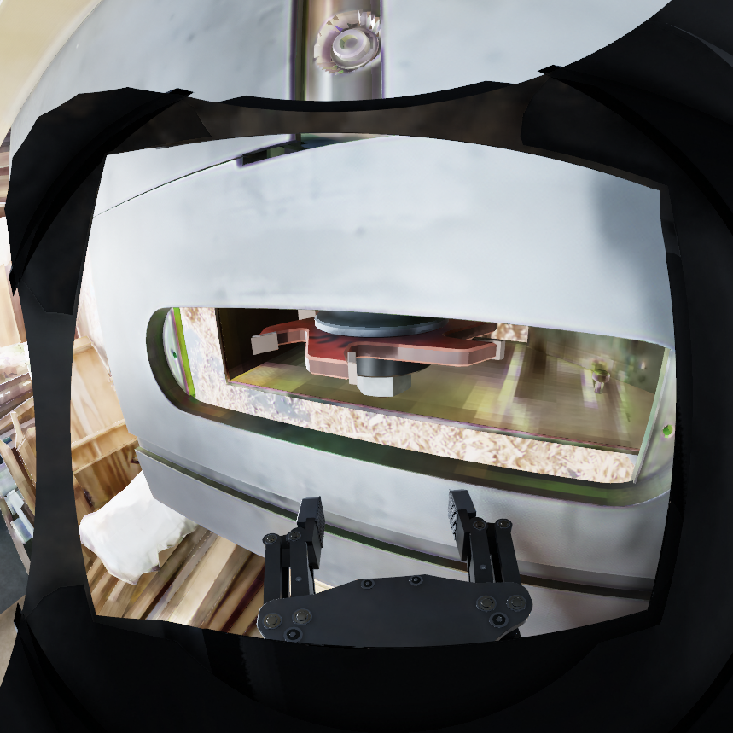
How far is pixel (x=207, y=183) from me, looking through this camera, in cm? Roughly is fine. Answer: 21 cm
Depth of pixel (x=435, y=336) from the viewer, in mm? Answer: 205 mm
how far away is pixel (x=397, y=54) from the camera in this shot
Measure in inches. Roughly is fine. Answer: 5 in
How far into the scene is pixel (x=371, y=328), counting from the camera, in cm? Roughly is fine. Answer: 20 cm
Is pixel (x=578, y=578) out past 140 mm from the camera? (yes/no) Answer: yes
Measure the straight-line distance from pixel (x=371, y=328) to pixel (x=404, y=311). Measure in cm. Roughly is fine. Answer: 3 cm
